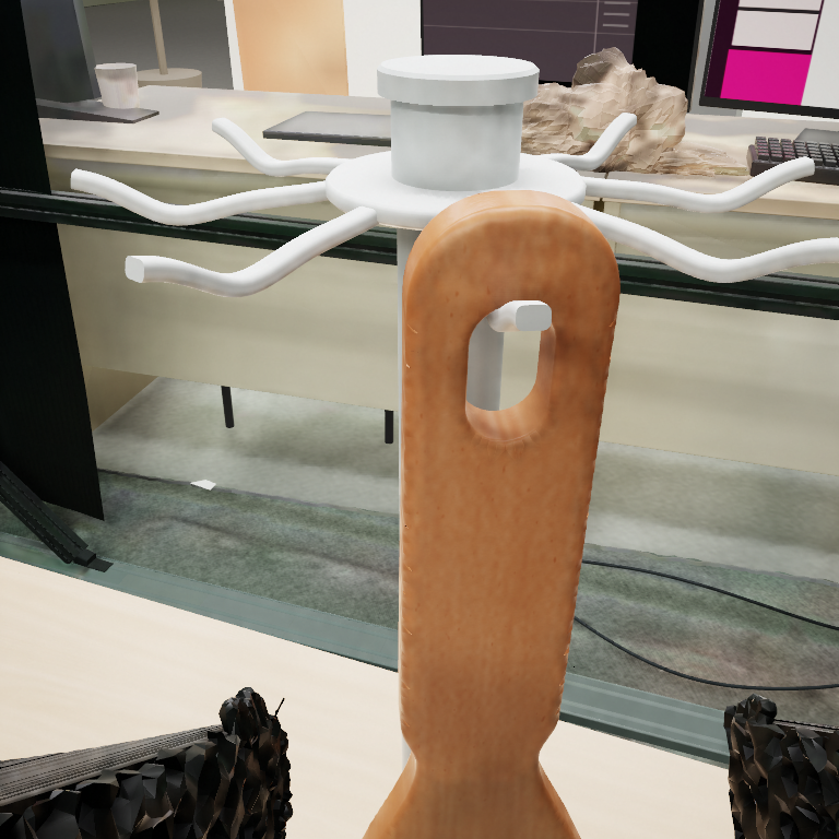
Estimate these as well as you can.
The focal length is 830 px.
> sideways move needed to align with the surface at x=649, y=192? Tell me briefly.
About 2.8 centimeters to the right.
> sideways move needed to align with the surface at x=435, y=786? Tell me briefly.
About 0.7 centimeters to the left.
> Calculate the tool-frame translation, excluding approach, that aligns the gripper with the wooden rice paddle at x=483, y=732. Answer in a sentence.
The gripper should go 0.1 centimeters to the right and 1.5 centimeters down.
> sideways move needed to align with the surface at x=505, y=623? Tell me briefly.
About 0.3 centimeters to the right.
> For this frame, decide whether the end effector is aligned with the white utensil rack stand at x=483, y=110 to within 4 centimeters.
no
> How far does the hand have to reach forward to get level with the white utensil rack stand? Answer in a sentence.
It's 3.4 centimeters.
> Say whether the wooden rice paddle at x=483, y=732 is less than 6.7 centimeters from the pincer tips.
yes
